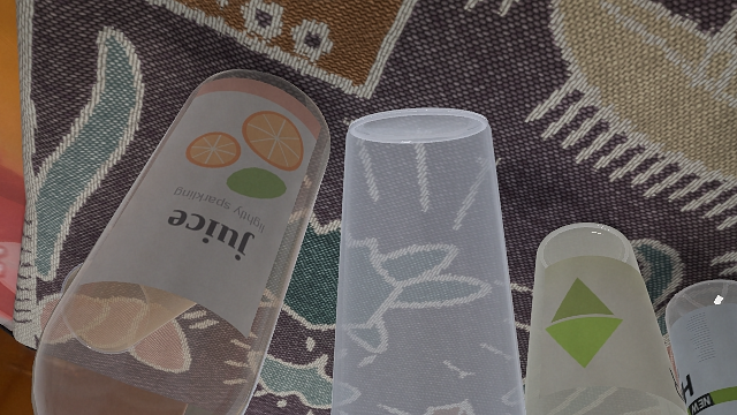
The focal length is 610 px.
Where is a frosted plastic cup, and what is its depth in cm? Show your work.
Pixel: (410, 164)
Endpoints: (339, 261), (507, 261)
Size in the image = 507 - 339 = 168 px
True size: about 5.3 cm
Depth = focal length * true size / size in the image = 610 * 5.3 / 168 = 19.2 cm
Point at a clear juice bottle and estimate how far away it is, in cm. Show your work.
Pixel: (232, 255)
Endpoints: (105, 229), (287, 287)
Size in the image = sqrt((287 - 105)^2 + (287 - 229)^2) = 191 px
True size: about 7.8 cm
Depth = focal length * true size / size in the image = 610 * 7.8 / 191 = 24.9 cm
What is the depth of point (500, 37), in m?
0.29
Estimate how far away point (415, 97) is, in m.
0.32
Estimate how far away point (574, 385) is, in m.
0.28
